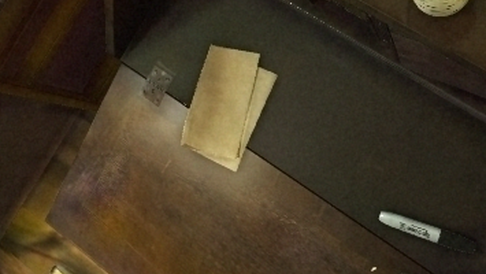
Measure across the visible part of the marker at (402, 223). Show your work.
Real span ≈ 8.7 cm
Opposite edges: (379, 215), (439, 236)
Span in pixels = √((439 - 379)² + (236 - 215)²) = 64 px
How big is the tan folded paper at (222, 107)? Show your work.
Real span ≈ 18.1 cm
Opposite edges: (202, 155), (247, 52)
Span in pixels = √((247 - 202)² + (155 - 52)²) = 112 px
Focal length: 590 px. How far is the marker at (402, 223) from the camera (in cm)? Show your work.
Depth = focal length · real span / span in pixels = 590 · 8.7 / 64 = 80.2 cm
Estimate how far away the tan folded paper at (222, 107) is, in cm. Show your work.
Depth = focal length · real span / span in pixels = 590 · 18.1 / 112 = 95.3 cm
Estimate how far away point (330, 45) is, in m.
0.898
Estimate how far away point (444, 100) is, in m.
0.846
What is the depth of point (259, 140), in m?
0.920
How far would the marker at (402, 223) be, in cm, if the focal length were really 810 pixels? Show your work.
Depth = focal length · real span / span in pixels = 810 · 8.7 / 64 = 110.1 cm
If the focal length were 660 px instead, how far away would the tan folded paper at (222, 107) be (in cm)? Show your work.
Depth = focal length · real span / span in pixels = 660 · 18.1 / 112 = 106.7 cm
